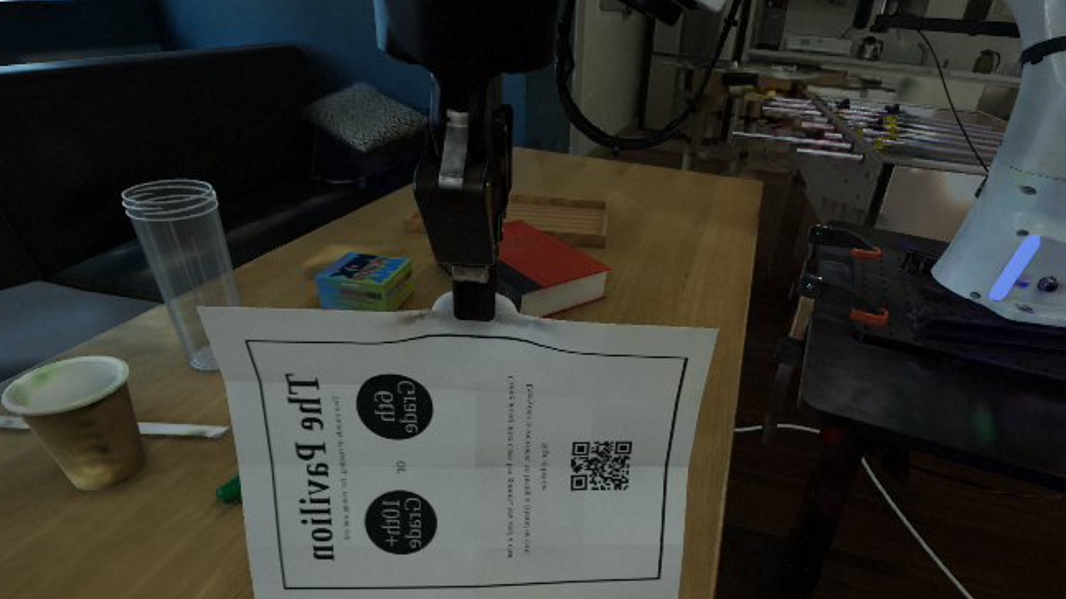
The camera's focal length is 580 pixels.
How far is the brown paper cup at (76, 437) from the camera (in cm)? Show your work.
Real size ≈ 11.2 cm
Endpoints: (60, 361), (87, 490)
Size in the image = √((87 − 60)² + (490 − 361)²) = 132 px
Depth = focal length × real size ÷ size in the image = 580 × 11.2 ÷ 132 = 49.2 cm
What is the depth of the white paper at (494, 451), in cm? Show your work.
Real size ≈ 28.0 cm
Endpoints: (239, 464), (692, 442)
Size in the image = √((692 − 239)² + (464 − 442)²) = 454 px
Depth = focal length × real size ÷ size in the image = 580 × 28.0 ÷ 454 = 35.8 cm
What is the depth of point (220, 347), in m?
0.32
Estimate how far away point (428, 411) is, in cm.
35.3
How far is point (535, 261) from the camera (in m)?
0.86
